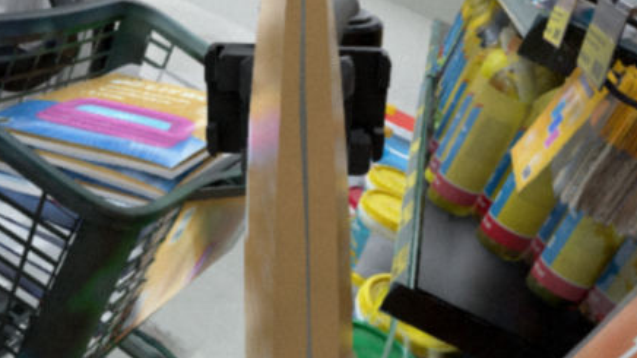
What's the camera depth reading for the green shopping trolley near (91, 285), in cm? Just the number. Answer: 66.2
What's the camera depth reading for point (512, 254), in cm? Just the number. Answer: 107.1
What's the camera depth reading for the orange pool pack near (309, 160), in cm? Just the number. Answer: 8.9
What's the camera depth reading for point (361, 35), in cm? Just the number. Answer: 46.9
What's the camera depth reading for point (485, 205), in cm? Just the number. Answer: 114.9
